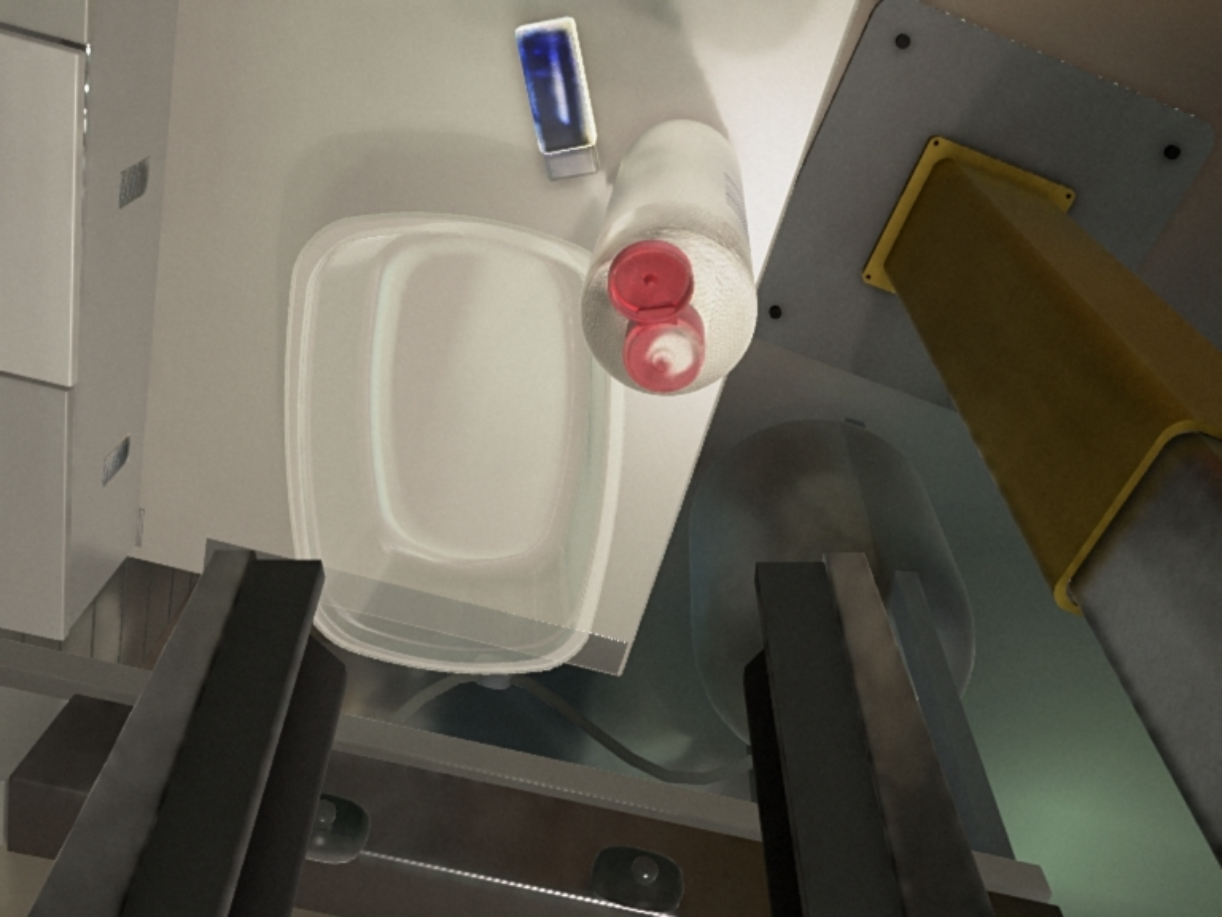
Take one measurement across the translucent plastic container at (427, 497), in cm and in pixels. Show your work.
Actual size ≈ 17.3 cm
Edges: (285, 442), (623, 442)
Size in the image = 623 - 285 = 338 px
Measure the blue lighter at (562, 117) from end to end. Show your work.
Actual size ≈ 7.5 cm
Edges: (543, 21), (574, 177)
Size in the image = sqrt((574 - 543)^2 + (177 - 21)^2) = 159 px
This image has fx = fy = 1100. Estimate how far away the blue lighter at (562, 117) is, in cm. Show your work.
Distance from the camera = focal length * actual size / size in the image = 1100 * 7.5 / 159 = 51.9 cm
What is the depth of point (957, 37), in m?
1.271
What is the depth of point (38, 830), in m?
0.684
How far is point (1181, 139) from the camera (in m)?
1.312
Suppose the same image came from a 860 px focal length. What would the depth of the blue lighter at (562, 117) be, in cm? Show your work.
Distance from the camera = focal length * actual size / size in the image = 860 * 7.5 / 159 = 40.6 cm
